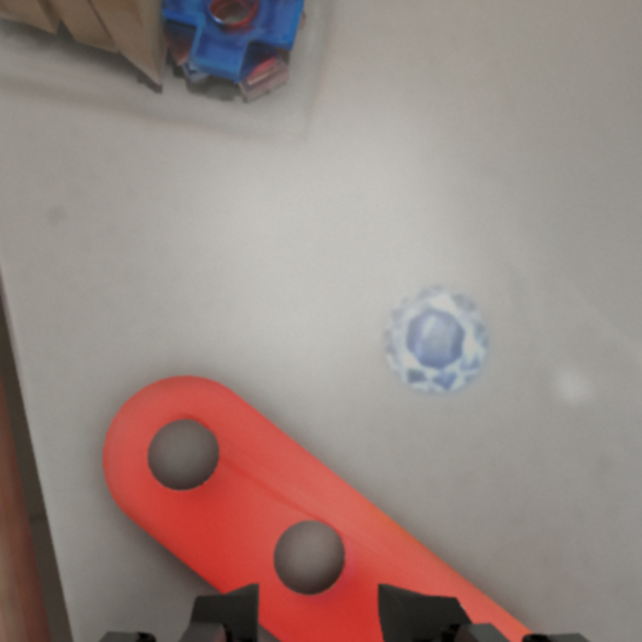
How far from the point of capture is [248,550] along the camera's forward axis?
302 mm

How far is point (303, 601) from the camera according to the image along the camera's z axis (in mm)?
302

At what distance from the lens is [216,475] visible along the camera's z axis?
0.30 m

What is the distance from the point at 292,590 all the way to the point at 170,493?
0.05 meters

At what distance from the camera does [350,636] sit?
303 mm

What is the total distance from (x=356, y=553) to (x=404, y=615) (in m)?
0.12

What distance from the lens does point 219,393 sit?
30.5 centimetres

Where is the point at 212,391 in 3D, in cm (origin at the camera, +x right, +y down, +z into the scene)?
(-3.5, 2.2, 30.5)

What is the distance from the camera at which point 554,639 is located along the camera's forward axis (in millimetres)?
149

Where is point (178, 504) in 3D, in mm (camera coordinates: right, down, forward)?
(-45, 57, 302)

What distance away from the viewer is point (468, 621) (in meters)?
0.18

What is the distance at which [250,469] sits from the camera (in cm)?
30.4

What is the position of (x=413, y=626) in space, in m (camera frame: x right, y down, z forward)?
(0.017, 0.055, 0.178)

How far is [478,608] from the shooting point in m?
0.31
